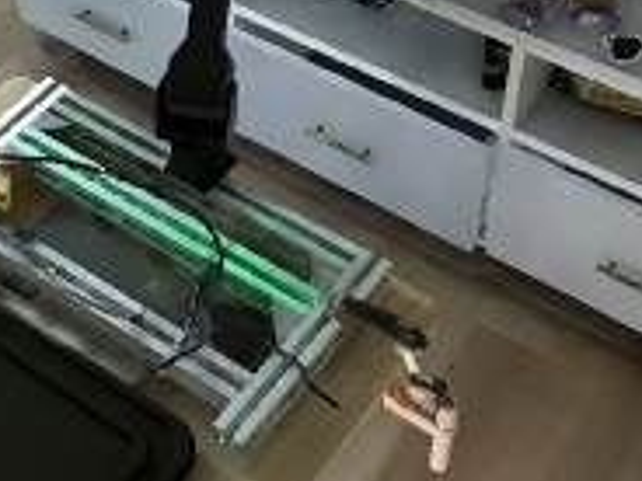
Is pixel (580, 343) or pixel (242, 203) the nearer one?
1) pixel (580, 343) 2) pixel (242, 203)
2
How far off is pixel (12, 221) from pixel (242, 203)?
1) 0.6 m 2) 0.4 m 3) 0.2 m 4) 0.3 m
4
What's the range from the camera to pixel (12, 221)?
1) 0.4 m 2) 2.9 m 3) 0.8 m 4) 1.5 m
4
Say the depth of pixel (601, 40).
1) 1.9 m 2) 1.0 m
1
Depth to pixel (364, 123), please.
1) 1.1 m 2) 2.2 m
2
